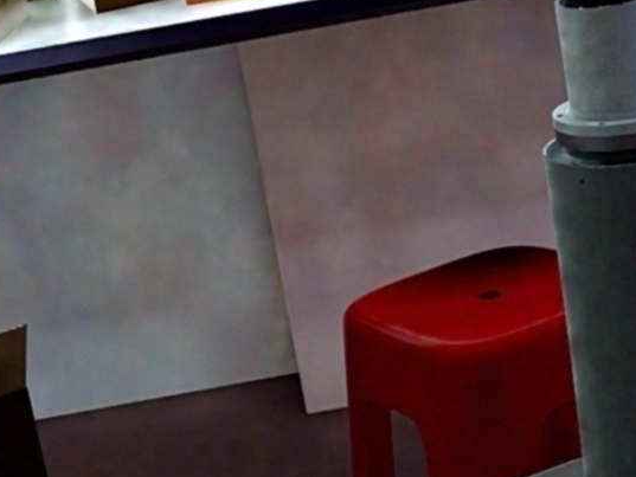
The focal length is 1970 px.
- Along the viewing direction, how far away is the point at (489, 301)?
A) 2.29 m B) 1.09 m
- A
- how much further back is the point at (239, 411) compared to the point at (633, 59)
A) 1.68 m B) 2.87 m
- A
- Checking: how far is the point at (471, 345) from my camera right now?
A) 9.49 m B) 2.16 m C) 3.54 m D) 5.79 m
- B
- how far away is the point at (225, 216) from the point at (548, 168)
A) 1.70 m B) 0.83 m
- A
